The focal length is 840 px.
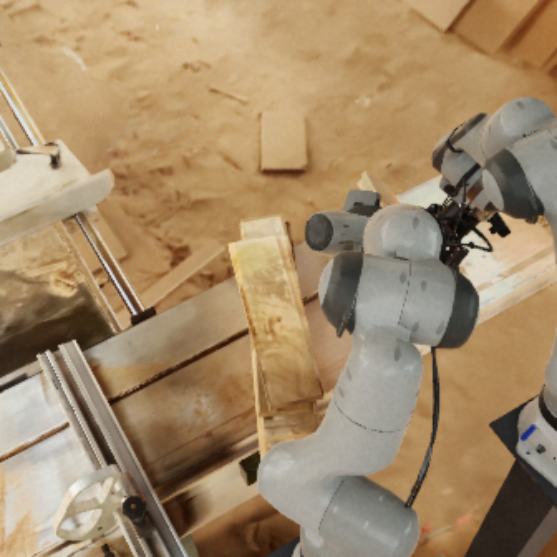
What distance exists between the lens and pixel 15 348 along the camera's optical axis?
1.803m

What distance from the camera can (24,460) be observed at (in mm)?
1656

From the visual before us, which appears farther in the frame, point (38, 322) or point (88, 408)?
point (38, 322)

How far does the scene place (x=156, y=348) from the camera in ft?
5.888

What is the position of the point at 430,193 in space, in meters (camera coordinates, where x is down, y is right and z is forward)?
(-0.203, 0.361, 2.021)

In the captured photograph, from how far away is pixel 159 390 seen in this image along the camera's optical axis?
1738mm

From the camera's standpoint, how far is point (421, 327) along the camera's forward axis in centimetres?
111.9

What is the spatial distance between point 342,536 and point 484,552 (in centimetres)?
110.1

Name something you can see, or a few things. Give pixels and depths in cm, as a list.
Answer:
- wooden plank (264,222): 179.2 cm
- yellow brown plank (280,343): 160.3 cm

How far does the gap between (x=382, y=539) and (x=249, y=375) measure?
2.069ft

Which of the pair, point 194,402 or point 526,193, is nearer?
point 526,193

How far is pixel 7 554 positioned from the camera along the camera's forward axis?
1551 millimetres

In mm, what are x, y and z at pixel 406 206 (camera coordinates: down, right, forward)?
(-103, 184, 1215)

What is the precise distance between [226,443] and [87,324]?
16.70 inches

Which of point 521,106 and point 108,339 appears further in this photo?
point 108,339

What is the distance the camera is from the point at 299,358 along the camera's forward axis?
1.584m

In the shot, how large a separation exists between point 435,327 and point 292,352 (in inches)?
20.17

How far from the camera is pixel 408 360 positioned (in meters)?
1.084
